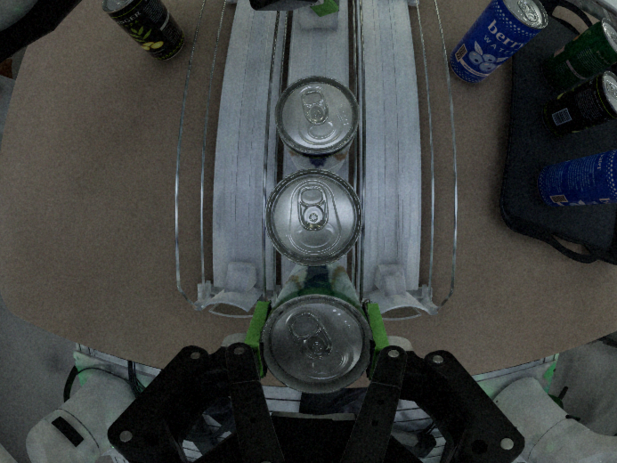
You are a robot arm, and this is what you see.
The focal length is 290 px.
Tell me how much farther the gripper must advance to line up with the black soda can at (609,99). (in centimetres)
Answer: 7 cm
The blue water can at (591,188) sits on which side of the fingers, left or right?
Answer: Right
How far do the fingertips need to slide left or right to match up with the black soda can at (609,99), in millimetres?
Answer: 298 mm right
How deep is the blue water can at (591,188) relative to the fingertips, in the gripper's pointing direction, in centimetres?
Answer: 6 cm
